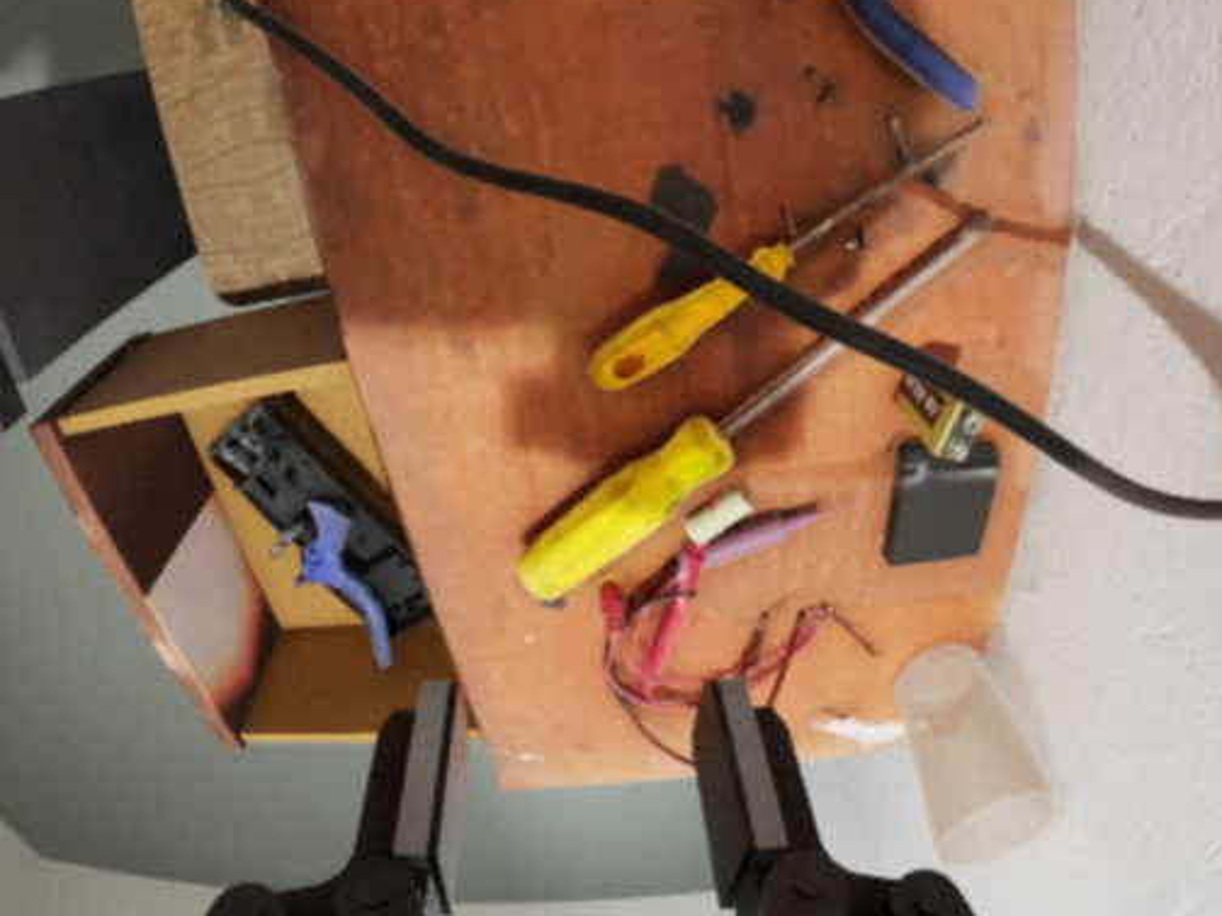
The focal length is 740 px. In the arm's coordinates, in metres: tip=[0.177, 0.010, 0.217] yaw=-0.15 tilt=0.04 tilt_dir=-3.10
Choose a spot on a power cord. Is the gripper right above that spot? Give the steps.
Power cord: at (851, 329)
Where the gripper would land: (579, 338)
Offset right in the picture ≈ 0.046 m
Offset up in the picture ≈ 0.066 m
Picture right, in the arm's axes = (cos(yaw), sin(yaw)) = (cos(-0.15), sin(-0.15)) = (0.989, -0.149)
Picture up, in the arm's axes = (-sin(yaw), cos(yaw)) = (0.149, 0.989)
Move = offset right × picture right + offset up × picture up = 0.046 × (0.989, -0.149) + 0.066 × (0.149, 0.989) = (0.055, 0.058) m
Target = tip + move = (0.177, 0.010) + (0.055, 0.058) = (0.232, 0.068) m
Distance to move = √(0.055² + 0.058²) = 0.080 m
Lined up (within 0.02 m)? 0.080 ≥ 0.02, so no
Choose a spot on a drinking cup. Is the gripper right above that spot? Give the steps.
Drinking cup: at (960, 732)
Where the gripper would land: (579, 338)
Offset right in the picture ≈ 0.199 m
Offset up in the picture ≈ -0.168 m
Picture right, in the arm's axes = (cos(yaw), sin(yaw)) = (cos(-0.15), sin(-0.15)) = (0.989, -0.149)
Picture up, in the arm's axes = (-sin(yaw), cos(yaw)) = (0.149, 0.989)
Move = offset right × picture right + offset up × picture up = 0.199 × (0.989, -0.149) + (-0.168) × (0.149, 0.989) = (0.172, -0.196) m
Target = tip + move = (0.177, 0.010) + (0.172, -0.196) = (0.349, -0.186) m
Distance to move = √(0.172² + (-0.196)²) = 0.261 m
Lined up (within 0.02 m)? 0.261 ≥ 0.02, so no
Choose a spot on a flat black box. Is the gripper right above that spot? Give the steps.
Flat black box: at (936, 506)
Where the gripper would land: (579, 338)
Offset right in the picture ≈ 0.165 m
Offset up in the picture ≈ -0.065 m
Picture right, in the arm's axes = (cos(yaw), sin(yaw)) = (cos(-0.15), sin(-0.15)) = (0.989, -0.149)
Picture up, in the arm's axes = (-sin(yaw), cos(yaw)) = (0.149, 0.989)
Move = offset right × picture right + offset up × picture up = 0.165 × (0.989, -0.149) + (-0.065) × (0.149, 0.989) = (0.153, -0.089) m
Target = tip + move = (0.177, 0.010) + (0.153, -0.089) = (0.330, -0.079) m
Distance to move = √(0.153² + (-0.089)²) = 0.177 m
Lined up (within 0.02 m)? 0.177 ≥ 0.02, so no
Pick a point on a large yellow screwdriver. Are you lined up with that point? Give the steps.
Large yellow screwdriver: at (540, 569)
Where the gripper would land: (579, 338)
Offset right in the picture ≈ -0.013 m
Offset up in the picture ≈ -0.092 m
Picture right, in the arm's axes = (cos(yaw), sin(yaw)) = (cos(-0.15), sin(-0.15)) = (0.989, -0.149)
Picture up, in the arm's axes = (-sin(yaw), cos(yaw)) = (0.149, 0.989)
Move = offset right × picture right + offset up × picture up = -0.013 × (0.989, -0.149) + (-0.092) × (0.149, 0.989) = (-0.027, -0.089) m
Target = tip + move = (0.177, 0.010) + (-0.027, -0.089) = (0.150, -0.079) m
Distance to move = √((-0.027)² + (-0.089)²) = 0.093 m
Lined up (within 0.02 m)? 0.093 ≥ 0.02, so no
